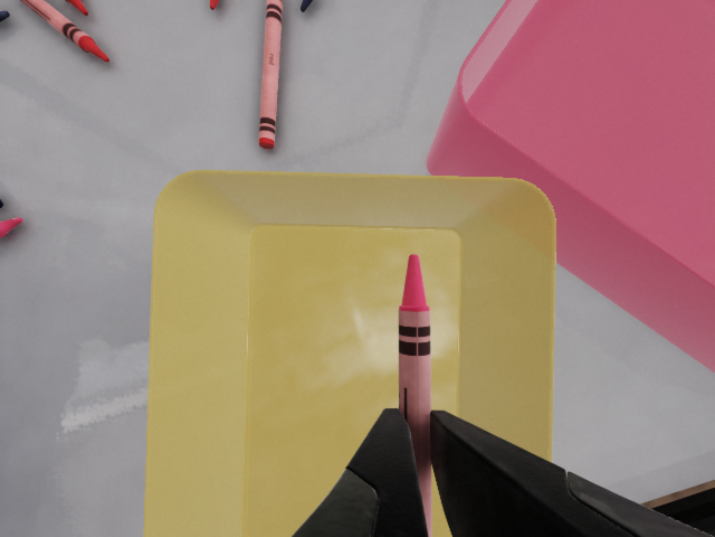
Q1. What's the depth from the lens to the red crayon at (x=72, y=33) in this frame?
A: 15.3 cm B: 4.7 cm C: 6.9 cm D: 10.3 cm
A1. A

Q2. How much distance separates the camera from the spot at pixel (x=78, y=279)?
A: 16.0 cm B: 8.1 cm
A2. A

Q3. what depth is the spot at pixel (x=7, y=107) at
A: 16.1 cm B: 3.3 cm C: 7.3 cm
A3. A

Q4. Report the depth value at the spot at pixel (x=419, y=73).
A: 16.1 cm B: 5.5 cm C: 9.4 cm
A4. A

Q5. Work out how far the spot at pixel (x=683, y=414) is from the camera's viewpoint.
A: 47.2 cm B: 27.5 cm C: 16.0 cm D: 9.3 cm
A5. C

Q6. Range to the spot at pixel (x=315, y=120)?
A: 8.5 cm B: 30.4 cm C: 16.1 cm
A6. C

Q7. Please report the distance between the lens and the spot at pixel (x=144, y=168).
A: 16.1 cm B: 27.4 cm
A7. A

